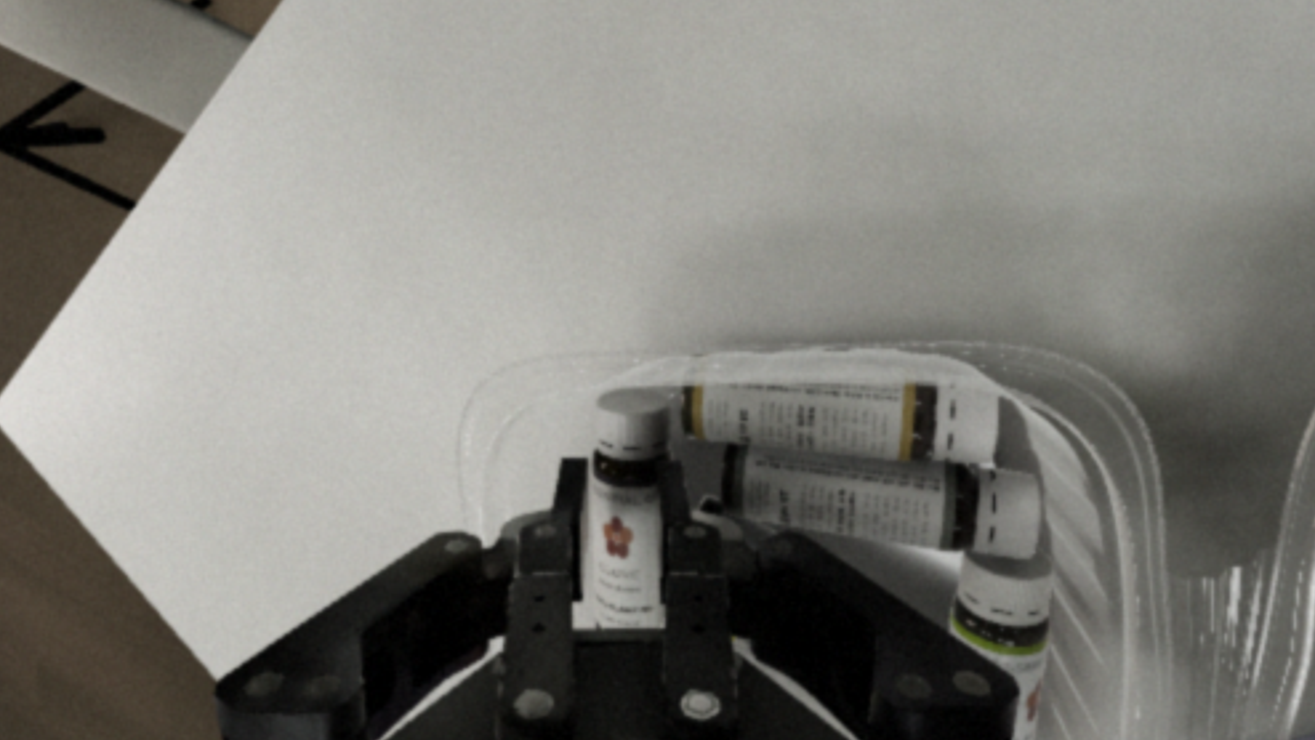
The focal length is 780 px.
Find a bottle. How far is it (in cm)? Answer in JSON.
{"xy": [815, 493], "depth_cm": 20.3}
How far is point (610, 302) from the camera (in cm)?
23.3
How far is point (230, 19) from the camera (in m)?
1.09
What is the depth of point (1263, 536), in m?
0.20
